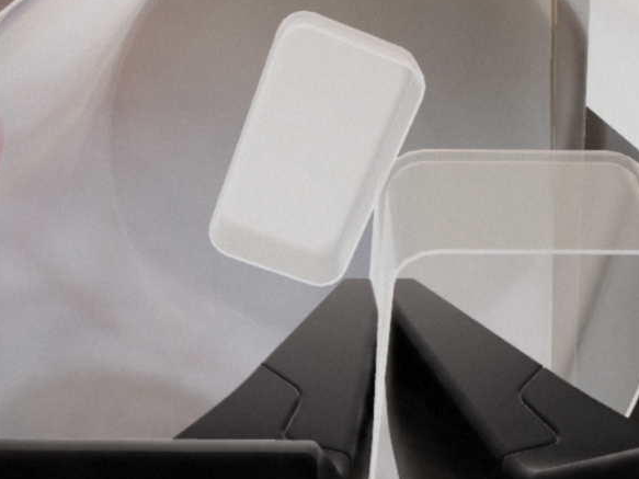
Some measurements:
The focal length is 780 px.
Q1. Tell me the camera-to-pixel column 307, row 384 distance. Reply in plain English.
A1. Somewhere near 7.2 cm.

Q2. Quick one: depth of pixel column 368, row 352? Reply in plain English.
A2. It's about 8.0 cm away.

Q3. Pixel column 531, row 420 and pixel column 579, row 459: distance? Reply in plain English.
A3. roughly 0.7 cm

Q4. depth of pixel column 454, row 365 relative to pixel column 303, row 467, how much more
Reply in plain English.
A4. Roughly 4.1 cm farther from the camera.

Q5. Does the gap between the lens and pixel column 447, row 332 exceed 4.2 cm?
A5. Yes

